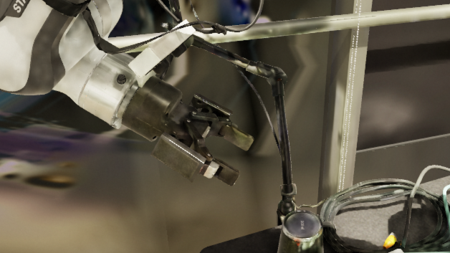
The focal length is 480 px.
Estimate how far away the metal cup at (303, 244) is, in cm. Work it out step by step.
Physical span ≈ 6.2 cm
Edge pixels: (279, 240), (323, 248)
Span in the image = √((323 - 279)² + (248 - 240)²) = 45 px
Depth = focal length · physical span / span in the image = 480 · 6.2 / 45 = 66.1 cm
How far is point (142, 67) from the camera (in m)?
0.540
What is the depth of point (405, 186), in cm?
80.5
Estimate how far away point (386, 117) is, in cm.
150.6
